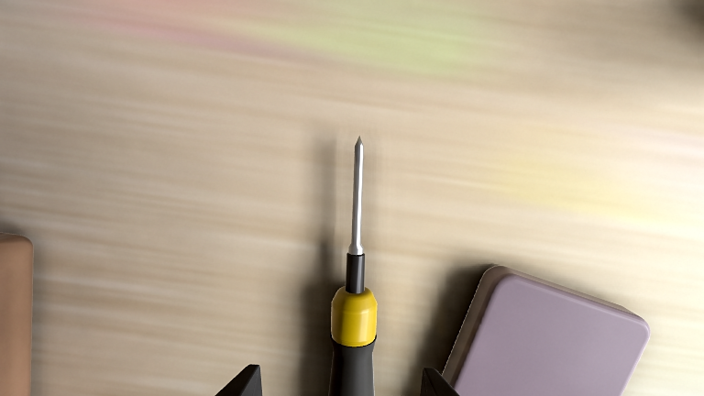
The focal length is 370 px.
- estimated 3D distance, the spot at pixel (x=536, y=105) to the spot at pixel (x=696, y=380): 16 cm
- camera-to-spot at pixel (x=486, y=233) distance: 18 cm
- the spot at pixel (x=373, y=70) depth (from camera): 17 cm
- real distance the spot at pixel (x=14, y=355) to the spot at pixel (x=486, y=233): 23 cm
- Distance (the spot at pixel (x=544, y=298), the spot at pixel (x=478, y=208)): 5 cm
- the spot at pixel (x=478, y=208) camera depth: 17 cm
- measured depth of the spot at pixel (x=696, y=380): 19 cm
